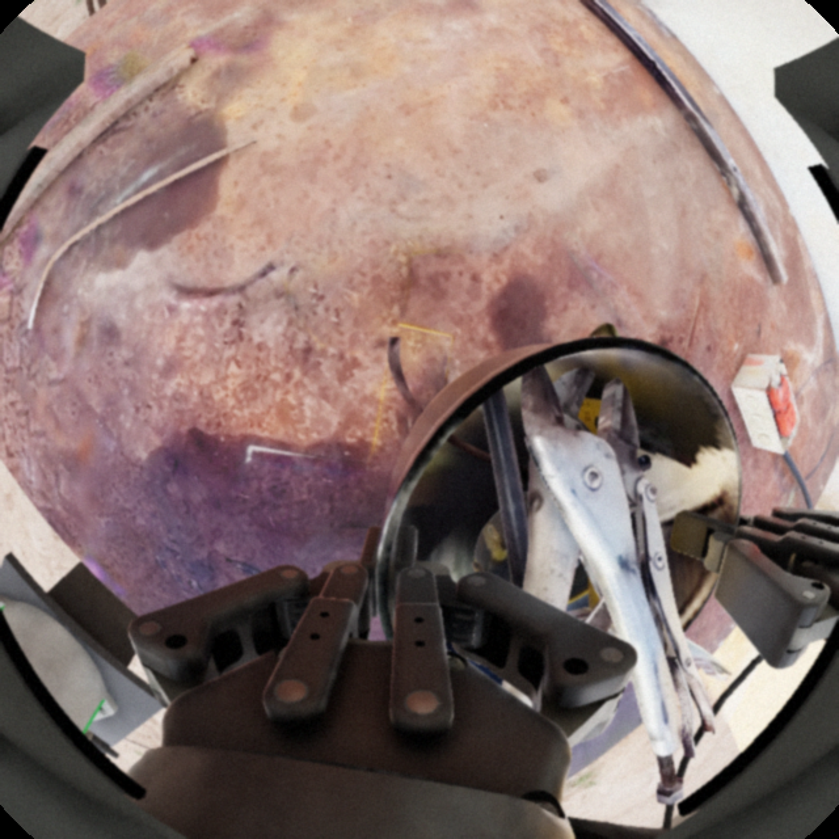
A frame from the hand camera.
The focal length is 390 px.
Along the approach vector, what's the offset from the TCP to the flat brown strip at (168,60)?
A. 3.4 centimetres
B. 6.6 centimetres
B
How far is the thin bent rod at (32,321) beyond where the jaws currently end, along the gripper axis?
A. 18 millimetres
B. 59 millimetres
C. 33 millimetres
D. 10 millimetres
B
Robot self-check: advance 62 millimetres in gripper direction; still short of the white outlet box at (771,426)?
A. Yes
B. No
A
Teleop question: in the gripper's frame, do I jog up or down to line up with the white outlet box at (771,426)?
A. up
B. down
A
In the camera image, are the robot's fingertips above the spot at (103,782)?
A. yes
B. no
A
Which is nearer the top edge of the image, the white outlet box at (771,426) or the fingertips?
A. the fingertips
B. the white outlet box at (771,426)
B
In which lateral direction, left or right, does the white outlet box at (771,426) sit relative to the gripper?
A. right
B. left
A
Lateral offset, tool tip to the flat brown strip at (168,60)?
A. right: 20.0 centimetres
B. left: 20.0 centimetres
B
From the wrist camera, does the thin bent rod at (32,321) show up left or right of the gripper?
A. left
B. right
A
